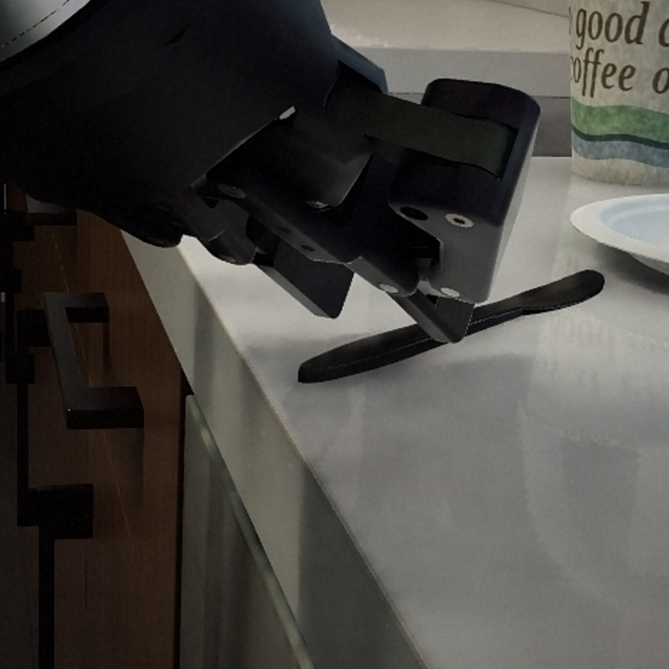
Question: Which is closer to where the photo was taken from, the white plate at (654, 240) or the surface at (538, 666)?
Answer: the surface at (538, 666)

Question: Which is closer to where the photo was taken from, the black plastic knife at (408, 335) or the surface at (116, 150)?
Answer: the surface at (116, 150)

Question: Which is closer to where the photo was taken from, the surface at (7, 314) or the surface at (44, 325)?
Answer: the surface at (44, 325)

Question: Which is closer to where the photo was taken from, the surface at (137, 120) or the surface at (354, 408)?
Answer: the surface at (137, 120)

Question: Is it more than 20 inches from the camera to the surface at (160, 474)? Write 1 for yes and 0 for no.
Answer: 1

